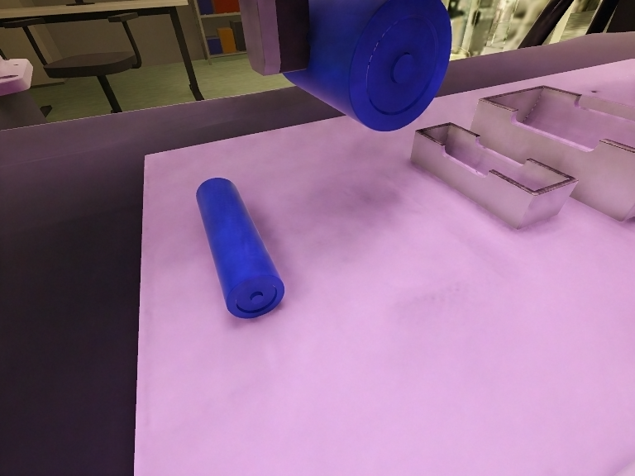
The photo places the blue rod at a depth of 2.5 inches.
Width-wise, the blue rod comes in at 0.5 inches.
